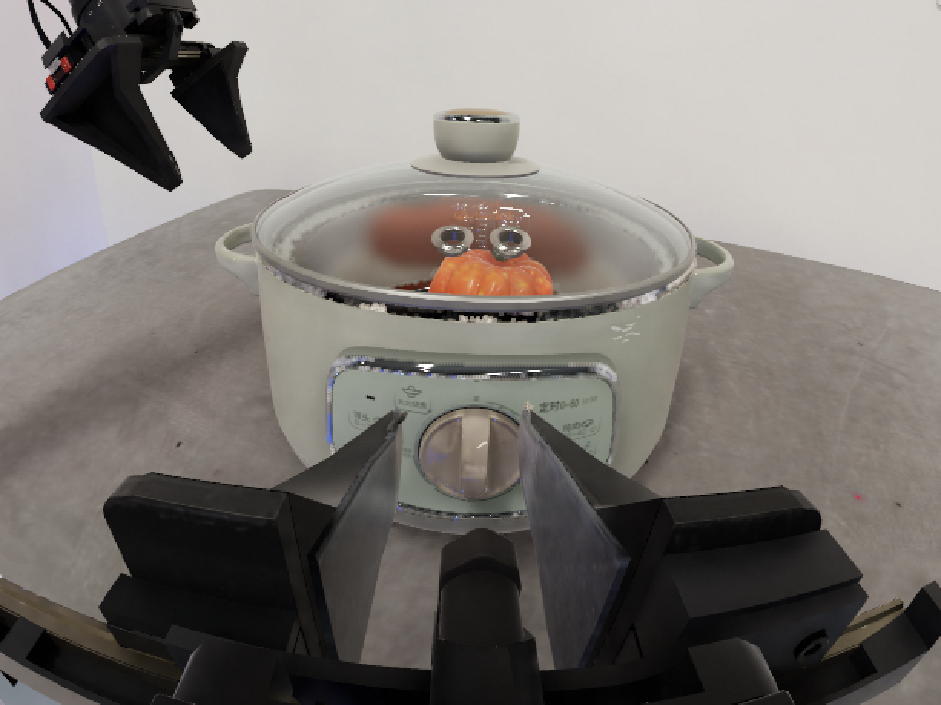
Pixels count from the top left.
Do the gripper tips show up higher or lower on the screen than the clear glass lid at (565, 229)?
lower
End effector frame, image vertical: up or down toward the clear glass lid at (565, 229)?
up
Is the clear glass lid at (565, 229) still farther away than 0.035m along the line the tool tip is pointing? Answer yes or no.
yes
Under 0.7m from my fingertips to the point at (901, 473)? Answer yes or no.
yes
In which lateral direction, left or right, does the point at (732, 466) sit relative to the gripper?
right
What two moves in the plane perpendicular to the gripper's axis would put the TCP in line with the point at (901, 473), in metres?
0.325 to the right, 0.111 down
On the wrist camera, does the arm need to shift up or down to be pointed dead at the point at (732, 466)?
down
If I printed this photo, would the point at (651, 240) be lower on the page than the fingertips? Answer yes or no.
no
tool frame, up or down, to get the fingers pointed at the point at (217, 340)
down
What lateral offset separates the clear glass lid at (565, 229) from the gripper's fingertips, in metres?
0.043 to the right
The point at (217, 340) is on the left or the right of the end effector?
left
